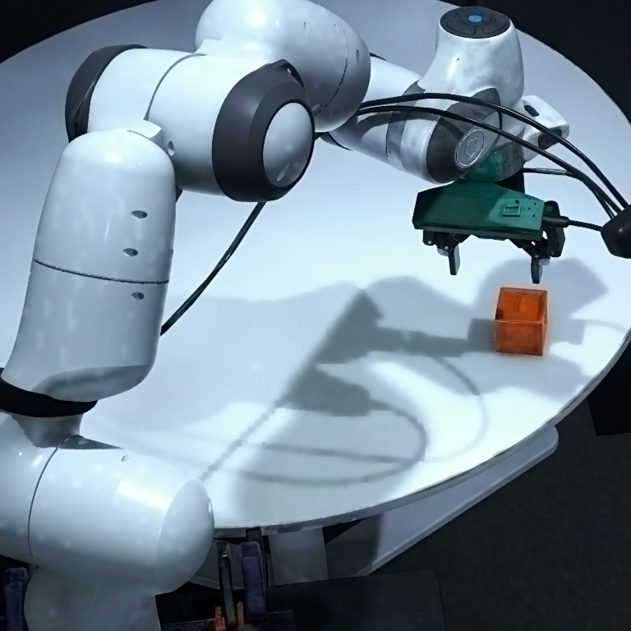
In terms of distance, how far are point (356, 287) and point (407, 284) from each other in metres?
0.06

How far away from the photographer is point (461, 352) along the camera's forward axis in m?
2.29

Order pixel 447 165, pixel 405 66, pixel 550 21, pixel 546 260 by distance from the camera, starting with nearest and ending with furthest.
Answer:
pixel 447 165 < pixel 546 260 < pixel 405 66 < pixel 550 21

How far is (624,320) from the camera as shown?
90.75 inches

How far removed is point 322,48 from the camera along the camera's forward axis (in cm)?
170.5

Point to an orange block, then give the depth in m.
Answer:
[527, 333], 2.257 m

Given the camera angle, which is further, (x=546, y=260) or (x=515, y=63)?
(x=546, y=260)

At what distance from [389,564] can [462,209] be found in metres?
1.10

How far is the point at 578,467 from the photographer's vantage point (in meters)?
3.14

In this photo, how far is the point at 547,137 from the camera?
6.834ft

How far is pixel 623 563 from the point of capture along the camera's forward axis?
3.00 m

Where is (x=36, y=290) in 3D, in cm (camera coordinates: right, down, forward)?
(-21.8, -2.0, 157.6)

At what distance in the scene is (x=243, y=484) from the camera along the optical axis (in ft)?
7.12

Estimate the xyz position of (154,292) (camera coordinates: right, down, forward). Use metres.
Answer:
(-0.126, -0.018, 1.580)

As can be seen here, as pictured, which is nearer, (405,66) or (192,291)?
(192,291)

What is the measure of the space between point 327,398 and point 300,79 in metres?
0.67

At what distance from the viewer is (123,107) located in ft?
5.32

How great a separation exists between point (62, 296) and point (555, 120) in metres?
0.71
